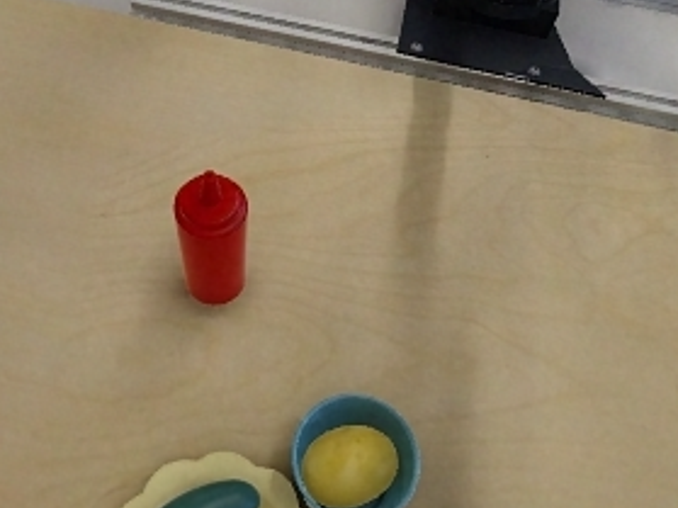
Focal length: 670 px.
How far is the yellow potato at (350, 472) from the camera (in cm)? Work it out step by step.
Actual size ≈ 3.4 cm
Edge pixels: (336, 428), (361, 503)
Size in pixels = sqrt((361 - 336)^2 + (503 - 428)^2) = 79 px
Depth = focal length * actual size / size in pixels = 670 * 3.4 / 79 = 28.8 cm
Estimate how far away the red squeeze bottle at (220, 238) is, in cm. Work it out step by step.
Actual size ≈ 3.3 cm
Edge pixels: (178, 238), (247, 238)
Size in pixels = 247 - 178 = 69 px
Depth = focal length * actual size / size in pixels = 670 * 3.3 / 69 = 32.0 cm
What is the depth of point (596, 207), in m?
0.434
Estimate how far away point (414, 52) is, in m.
0.481
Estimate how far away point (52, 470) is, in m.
0.326
